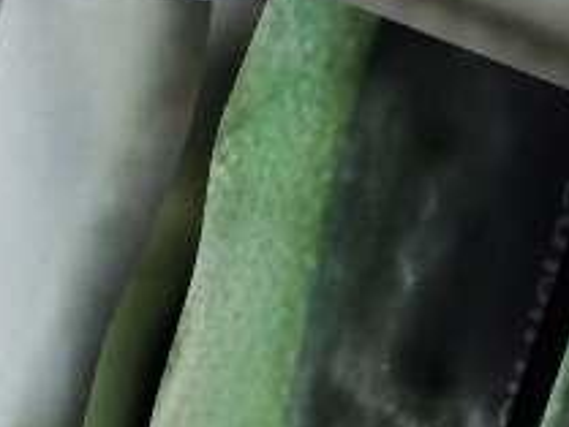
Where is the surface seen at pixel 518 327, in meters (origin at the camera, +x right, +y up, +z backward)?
(0.026, -0.013, -0.549)

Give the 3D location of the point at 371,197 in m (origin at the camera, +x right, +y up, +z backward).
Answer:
(0.009, 0.002, -0.534)

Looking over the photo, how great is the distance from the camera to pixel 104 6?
0.546 meters

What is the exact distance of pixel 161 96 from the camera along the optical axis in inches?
21.78

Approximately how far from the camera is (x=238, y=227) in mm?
525

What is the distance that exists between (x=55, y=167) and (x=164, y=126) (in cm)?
1.4

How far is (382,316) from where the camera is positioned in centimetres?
53.9

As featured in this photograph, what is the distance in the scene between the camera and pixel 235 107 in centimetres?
52.1

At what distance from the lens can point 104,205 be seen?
55.1cm

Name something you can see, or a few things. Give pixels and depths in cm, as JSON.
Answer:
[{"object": "tea sachet", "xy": [358, 376], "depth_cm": 53.9}]

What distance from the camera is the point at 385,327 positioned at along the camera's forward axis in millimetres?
539

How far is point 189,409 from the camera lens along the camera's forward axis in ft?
1.738
